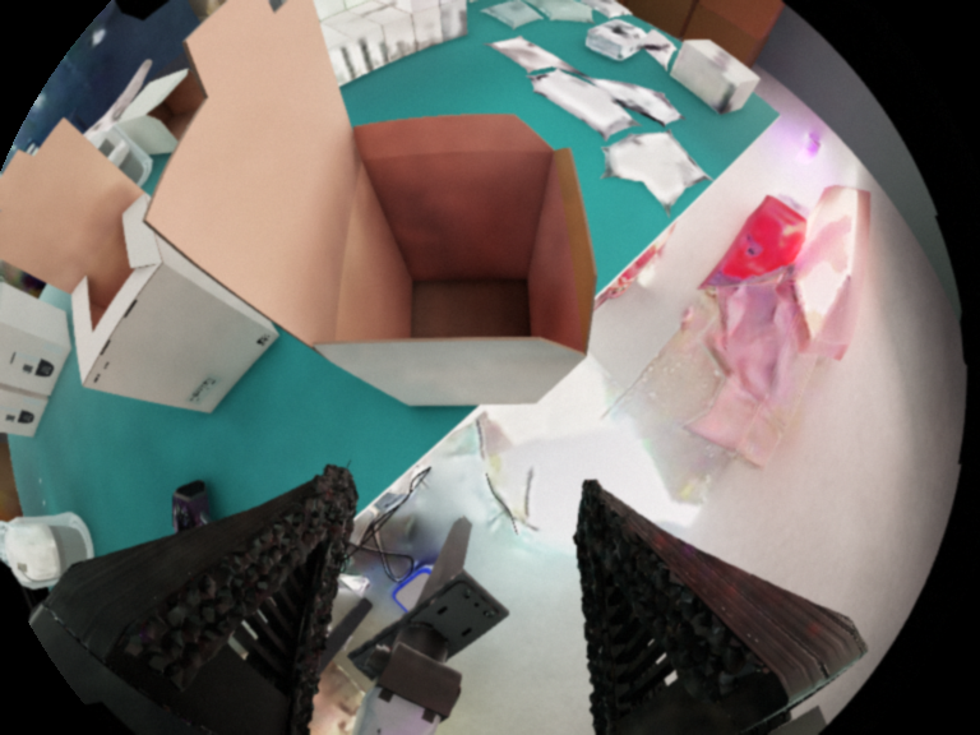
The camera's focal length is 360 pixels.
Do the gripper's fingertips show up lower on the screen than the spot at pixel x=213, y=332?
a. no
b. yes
b. yes
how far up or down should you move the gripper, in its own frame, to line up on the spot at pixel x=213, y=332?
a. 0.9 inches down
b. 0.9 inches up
a. 0.9 inches down
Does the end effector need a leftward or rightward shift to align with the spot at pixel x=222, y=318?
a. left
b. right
a. left
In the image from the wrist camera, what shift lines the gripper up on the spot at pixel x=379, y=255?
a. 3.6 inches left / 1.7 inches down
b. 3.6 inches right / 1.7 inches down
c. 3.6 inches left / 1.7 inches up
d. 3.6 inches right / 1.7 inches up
c. 3.6 inches left / 1.7 inches up
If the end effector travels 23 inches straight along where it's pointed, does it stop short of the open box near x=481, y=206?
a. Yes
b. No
b. No
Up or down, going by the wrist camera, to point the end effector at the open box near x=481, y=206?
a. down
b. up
b. up
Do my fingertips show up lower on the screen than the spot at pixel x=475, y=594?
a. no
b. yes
a. no
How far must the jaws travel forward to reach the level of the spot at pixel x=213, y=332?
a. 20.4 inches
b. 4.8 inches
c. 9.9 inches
c. 9.9 inches
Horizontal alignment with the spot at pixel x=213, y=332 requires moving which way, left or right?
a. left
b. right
a. left
